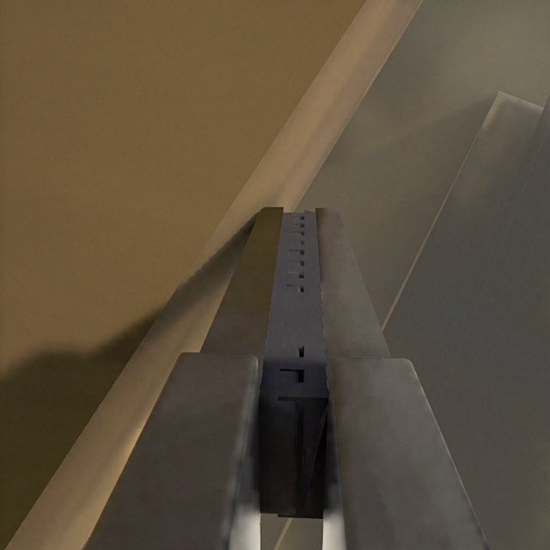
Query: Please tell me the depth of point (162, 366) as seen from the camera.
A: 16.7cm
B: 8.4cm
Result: B
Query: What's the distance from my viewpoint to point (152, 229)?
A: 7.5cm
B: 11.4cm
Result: A
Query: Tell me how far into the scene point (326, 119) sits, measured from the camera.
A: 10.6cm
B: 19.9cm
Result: A
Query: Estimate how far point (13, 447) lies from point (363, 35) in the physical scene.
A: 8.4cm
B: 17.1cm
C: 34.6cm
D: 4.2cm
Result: A
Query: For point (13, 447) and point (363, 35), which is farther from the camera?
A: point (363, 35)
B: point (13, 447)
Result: A
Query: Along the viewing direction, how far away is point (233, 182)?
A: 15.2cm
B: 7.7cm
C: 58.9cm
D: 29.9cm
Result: B
